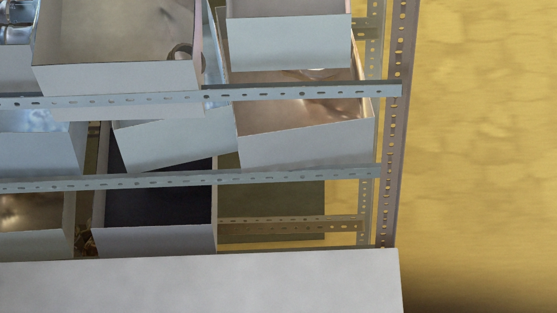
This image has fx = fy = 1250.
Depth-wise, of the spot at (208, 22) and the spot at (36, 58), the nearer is the spot at (36, 58).
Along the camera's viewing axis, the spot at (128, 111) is 5.5 ft out.
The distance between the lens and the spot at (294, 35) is 5.3 ft.
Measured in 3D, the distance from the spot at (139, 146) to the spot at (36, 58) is 1.0 ft.
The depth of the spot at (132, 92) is 5.4 ft.
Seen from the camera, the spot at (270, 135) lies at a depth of 6.0 ft.
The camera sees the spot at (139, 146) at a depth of 6.1 ft.
